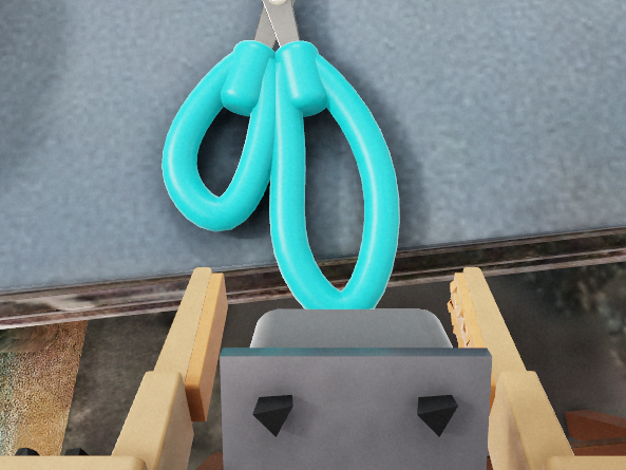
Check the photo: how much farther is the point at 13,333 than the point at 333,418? 73.7cm, approximately.
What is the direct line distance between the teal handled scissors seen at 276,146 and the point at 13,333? Straight line: 73.3cm.
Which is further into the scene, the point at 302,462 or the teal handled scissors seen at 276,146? That would be the teal handled scissors seen at 276,146.
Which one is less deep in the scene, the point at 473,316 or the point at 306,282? It's the point at 473,316.
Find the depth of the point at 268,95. Around 19.5cm.
